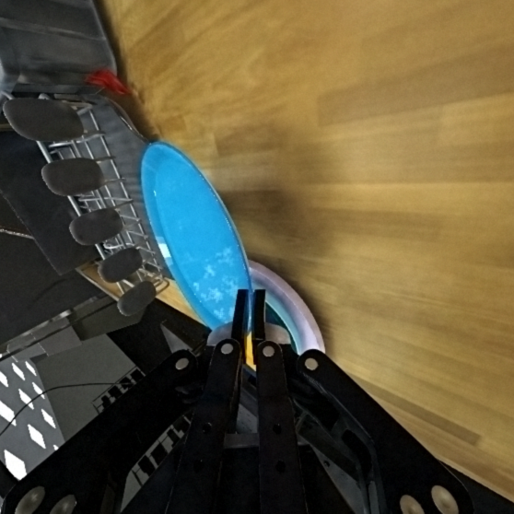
Prompt: Relative to my gripper, is the dish rack at 113,151 on the left or the right?
Response: Left.

Prompt: Relative to my gripper, is the pale lavender plate at 309,341 on the left or the right?
Response: Right.

Prompt: How much more must the gripper move forward for its fingers to be level with the pale lavender plate at 309,341, in millimeters?
Response: 87 millimetres.

